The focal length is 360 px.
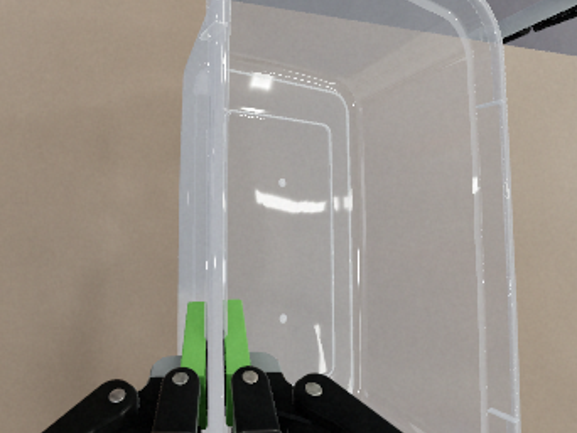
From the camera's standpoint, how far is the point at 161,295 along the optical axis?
25.5cm

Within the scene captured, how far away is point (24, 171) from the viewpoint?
0.21 metres

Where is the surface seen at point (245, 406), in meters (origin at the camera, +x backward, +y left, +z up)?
(-0.104, 0.015, -0.053)

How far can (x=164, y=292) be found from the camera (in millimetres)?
256

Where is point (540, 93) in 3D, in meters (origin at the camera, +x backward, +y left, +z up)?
(-0.429, -0.246, 0.132)

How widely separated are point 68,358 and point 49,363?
0.040ft

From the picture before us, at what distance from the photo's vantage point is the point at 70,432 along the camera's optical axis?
8.8cm

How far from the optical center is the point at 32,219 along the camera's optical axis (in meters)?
0.21

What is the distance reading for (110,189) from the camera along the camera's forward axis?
0.24 metres

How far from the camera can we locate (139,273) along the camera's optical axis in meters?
0.25

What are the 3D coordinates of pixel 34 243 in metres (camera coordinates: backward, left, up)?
(-0.214, 0.177, -0.018)

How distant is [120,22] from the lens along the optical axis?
235 millimetres

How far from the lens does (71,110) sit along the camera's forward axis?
222 millimetres
